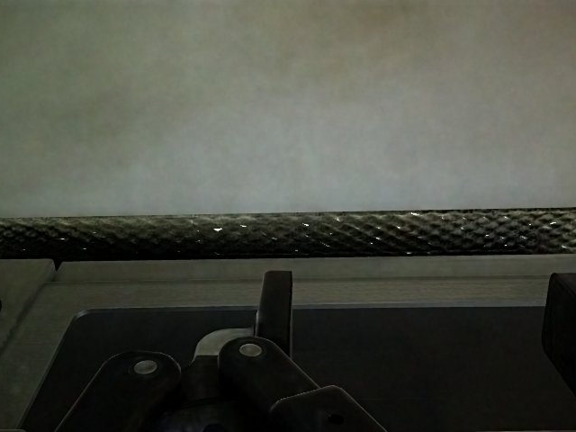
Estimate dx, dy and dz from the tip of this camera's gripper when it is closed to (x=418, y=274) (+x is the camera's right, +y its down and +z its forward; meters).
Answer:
(0.047, 0.014, 0.229)

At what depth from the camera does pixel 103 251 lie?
445 millimetres

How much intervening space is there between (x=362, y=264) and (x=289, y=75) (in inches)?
4.96

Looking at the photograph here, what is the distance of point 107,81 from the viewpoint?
39.7cm

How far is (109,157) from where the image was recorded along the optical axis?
1.370 ft

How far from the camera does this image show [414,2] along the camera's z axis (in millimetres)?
379

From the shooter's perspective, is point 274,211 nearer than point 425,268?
No

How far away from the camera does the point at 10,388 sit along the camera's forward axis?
0.30 meters

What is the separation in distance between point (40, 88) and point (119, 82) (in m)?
0.05

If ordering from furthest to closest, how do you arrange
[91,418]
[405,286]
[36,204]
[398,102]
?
[36,204] → [398,102] → [405,286] → [91,418]

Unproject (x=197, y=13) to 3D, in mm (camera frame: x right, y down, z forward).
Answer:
(-53, -118, 380)

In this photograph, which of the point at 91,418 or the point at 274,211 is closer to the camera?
the point at 91,418

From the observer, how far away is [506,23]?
0.39m

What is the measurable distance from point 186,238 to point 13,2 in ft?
0.58

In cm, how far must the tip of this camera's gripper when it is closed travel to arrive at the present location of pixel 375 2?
25.4

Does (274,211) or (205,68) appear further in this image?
(274,211)

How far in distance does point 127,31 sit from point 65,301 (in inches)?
6.36

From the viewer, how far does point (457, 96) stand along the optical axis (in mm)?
404

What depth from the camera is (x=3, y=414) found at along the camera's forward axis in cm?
28.6

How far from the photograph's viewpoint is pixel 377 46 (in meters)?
0.39

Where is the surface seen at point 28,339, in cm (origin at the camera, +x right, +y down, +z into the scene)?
(-13.5, 6.4, 33.6)

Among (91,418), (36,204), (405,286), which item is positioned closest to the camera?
(91,418)

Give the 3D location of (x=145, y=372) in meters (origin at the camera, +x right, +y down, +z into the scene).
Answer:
(-0.025, 0.027, 0.113)

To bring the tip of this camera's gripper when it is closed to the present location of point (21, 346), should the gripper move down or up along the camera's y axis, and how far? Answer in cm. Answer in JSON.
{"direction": "down", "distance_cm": 4.5}

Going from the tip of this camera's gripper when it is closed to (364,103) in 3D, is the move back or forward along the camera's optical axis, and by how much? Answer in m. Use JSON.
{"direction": "forward", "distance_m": 0.233}

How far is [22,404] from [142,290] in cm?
10.3

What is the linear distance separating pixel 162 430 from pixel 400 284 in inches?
11.08
